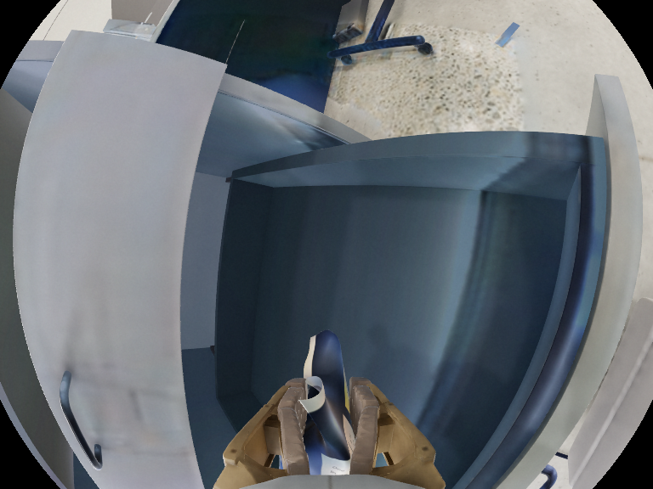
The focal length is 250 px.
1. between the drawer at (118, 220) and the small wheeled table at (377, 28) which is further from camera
small wheeled table
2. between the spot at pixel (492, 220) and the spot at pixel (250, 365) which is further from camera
spot at pixel (250, 365)
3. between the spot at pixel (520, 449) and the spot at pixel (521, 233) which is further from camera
spot at pixel (521, 233)
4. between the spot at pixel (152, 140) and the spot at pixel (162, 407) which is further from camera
spot at pixel (162, 407)
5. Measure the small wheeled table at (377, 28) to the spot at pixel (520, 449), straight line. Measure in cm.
116
